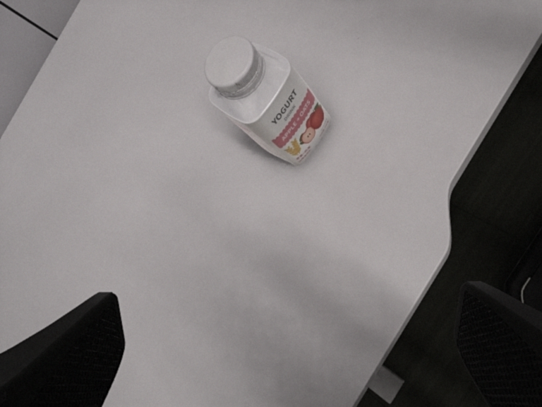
**Question:** Camera distance of the surface at <73, 179>?
**Answer:** 50.6 cm

**Question:** How far off is the surface at <199, 119> from whoever took this picture?
**Answer:** 44.0 cm

**Question:** Please tell me the depth of the bottle cap at <235, 51> as seen from the camera.
**Answer:** 27.5 cm

**Question:** Estimate how far the bottle cap at <235, 51> lies from the surface at <73, 179> in the physical scene.
**Answer:** 32.8 cm

**Question:** Is it the case that the yogurt drink bottle at <272, 112> lies farther from the camera than the surface at <427, 19>?
**Answer:** no

**Question:** How much distance separates the camera from the surface at <169, 344>?
**Answer:** 39.0 cm

**Question:** depth from camera for the surface at <189, 179>
**Answer:** 42.7 cm

**Question:** Which object has the greater depth, the surface at <236, 109> or the surface at <325, 166>?
**Answer:** the surface at <325, 166>

